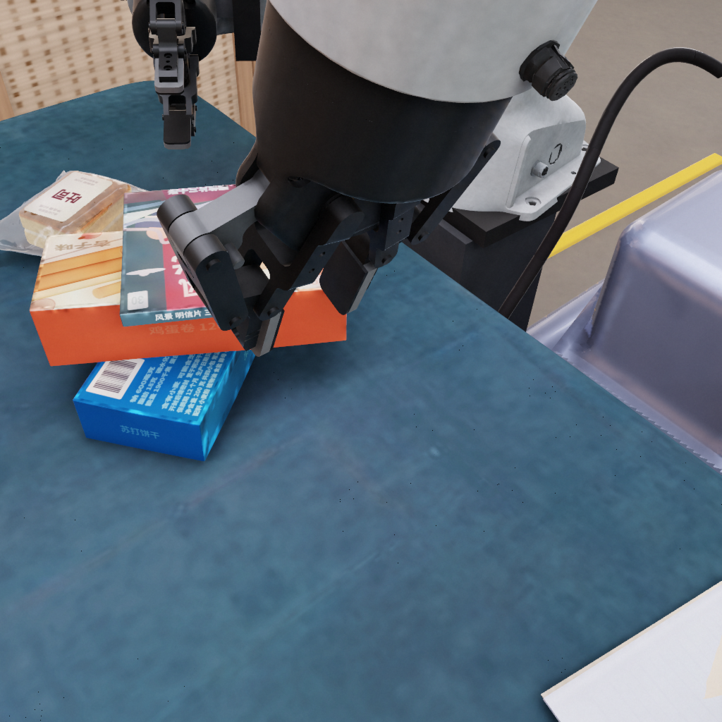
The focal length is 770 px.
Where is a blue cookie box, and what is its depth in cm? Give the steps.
Pixel: (192, 398)
Endpoints: (79, 417), (232, 404)
Apparent size = √((232 − 79)² + (417 − 404)²) = 154 px
Real size ≈ 11.4 cm
Distance = focal length × real size ÷ apparent size = 770 × 11.4 ÷ 154 = 57.0 cm
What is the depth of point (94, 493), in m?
0.56
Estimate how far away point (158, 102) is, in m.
0.95
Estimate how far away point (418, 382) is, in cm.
64.0
